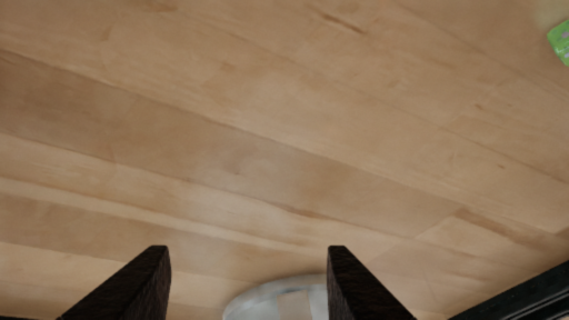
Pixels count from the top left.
Estimate the distance that separates pixel (67,112) and pixel (413,66).
A. 15.1 cm
B. 7.2 cm
C. 31.6 cm
Answer: A.
depth of pixel (89,300)
A. 11.6 cm
B. 17.3 cm
C. 7.8 cm
Answer: A.
How far off is pixel (89,300) from pixel (417,40)?
A. 169.4 cm
B. 81.2 cm
C. 38.9 cm
D. 18.6 cm
Answer: D.
Between pixel (23,239) and pixel (0,16), what's closest to the camera?
A. pixel (23,239)
B. pixel (0,16)
Answer: B.
Let me know the depth of pixel (417,40).
A. 16.6 cm
B. 6.9 cm
C. 10.7 cm
D. 25.9 cm
Answer: D.
Which one is more distant from the lens: pixel (413,66) or pixel (462,190)?
A. pixel (413,66)
B. pixel (462,190)
Answer: B.
What depth does the camera see pixel (67,112) at?
A. 48.0 cm
B. 26.1 cm
Answer: B.
